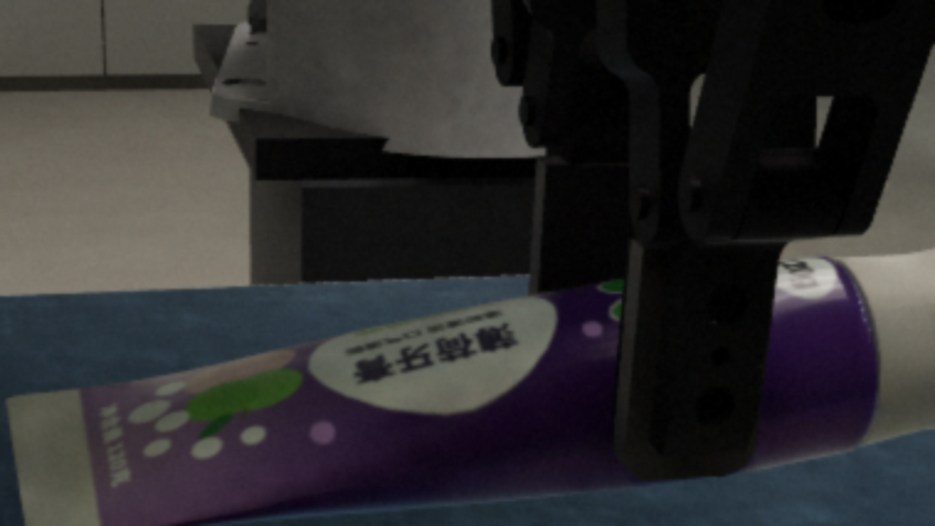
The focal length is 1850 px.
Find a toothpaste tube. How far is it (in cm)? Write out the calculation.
Pixel: (474, 371)
Edges: (17, 478), (613, 386)
Apparent size = √((613 - 17)² + (478 - 386)²) = 603 px
True size ≈ 9.1 cm
Distance = focal length × true size / apparent size = 1850 × 9.1 / 603 = 27.9 cm
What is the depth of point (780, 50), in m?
0.226
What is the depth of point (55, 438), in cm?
28.9
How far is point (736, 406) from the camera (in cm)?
27.6
